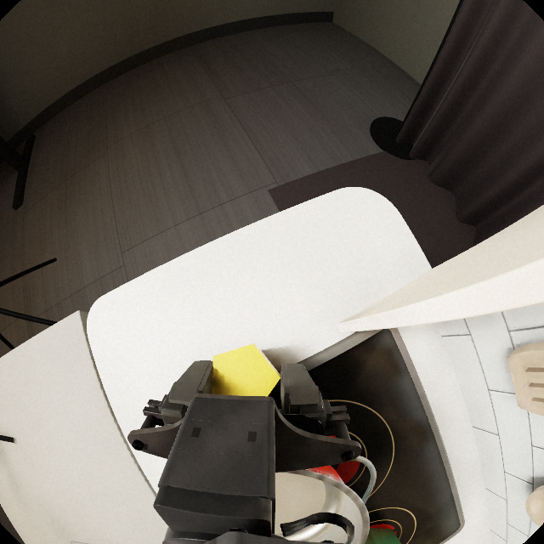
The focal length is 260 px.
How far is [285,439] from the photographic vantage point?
81 millimetres

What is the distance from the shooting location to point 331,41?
1.17 meters

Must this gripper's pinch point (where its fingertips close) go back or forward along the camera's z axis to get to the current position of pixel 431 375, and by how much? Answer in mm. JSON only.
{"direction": "forward", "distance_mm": 20}

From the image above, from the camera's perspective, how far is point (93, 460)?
0.806 ft

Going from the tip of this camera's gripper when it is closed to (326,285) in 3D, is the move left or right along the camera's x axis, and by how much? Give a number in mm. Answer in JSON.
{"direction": "right", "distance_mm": 55}

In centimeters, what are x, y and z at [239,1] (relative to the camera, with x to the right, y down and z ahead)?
(-21.1, -174.7, 96.5)

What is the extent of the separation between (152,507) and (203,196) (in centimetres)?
86.1

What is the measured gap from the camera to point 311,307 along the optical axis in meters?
0.18

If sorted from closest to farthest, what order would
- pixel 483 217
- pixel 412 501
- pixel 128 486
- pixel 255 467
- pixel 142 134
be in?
1. pixel 255 467
2. pixel 412 501
3. pixel 128 486
4. pixel 483 217
5. pixel 142 134

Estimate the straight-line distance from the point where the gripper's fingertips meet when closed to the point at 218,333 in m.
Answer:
0.04

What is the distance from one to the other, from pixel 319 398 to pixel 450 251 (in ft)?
3.04

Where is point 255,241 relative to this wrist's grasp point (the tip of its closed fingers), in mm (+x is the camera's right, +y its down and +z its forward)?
(1, -86, 50)

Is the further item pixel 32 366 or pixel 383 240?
pixel 32 366

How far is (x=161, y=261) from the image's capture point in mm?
779

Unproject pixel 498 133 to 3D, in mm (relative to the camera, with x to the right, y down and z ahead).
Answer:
(702, -431, 481)

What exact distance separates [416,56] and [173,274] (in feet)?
5.68

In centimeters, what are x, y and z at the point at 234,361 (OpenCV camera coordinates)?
(-2.1, 5.0, 13.5)

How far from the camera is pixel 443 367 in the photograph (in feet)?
0.55

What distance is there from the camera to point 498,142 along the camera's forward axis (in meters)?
0.51

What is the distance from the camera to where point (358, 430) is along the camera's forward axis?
155mm

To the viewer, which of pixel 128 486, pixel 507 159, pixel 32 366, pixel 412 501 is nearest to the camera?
pixel 412 501

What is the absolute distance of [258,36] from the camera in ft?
3.88

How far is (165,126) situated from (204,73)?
450 mm

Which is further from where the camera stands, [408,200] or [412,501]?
[408,200]

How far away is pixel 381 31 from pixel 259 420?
6.505 feet

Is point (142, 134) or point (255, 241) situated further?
point (142, 134)

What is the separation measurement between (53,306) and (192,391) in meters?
1.04
